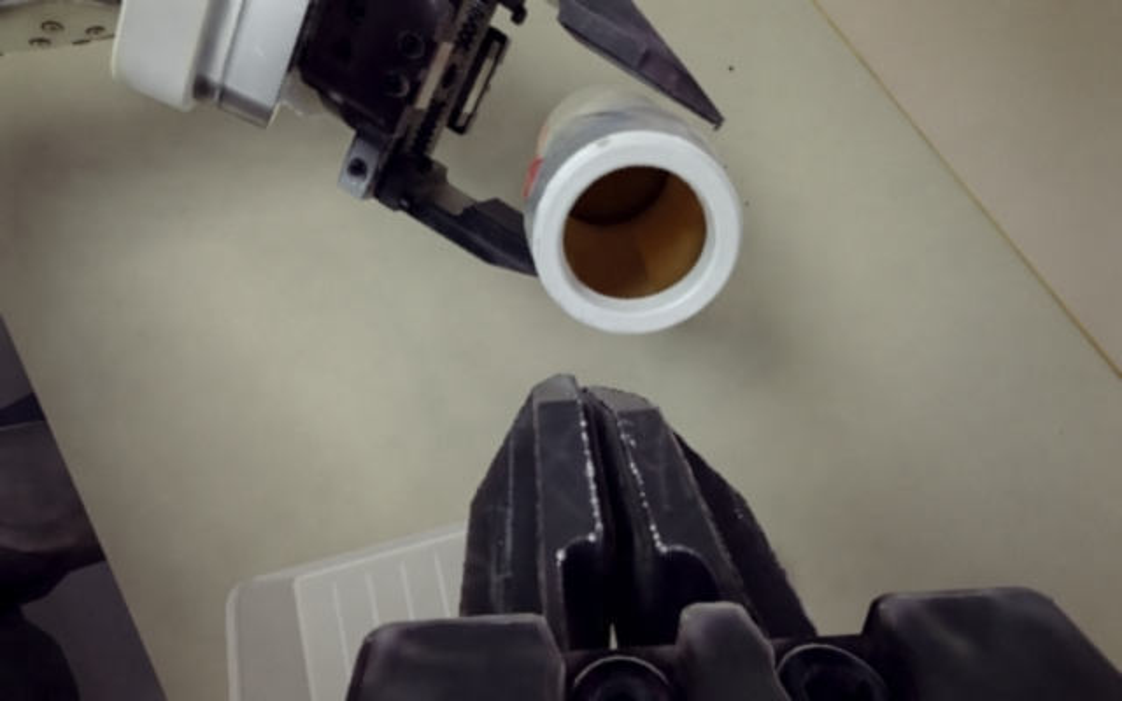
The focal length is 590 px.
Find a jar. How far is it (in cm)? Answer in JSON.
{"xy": [654, 223], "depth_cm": 20.6}
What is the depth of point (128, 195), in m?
0.27
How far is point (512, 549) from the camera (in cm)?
6.4
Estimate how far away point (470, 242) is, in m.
0.18
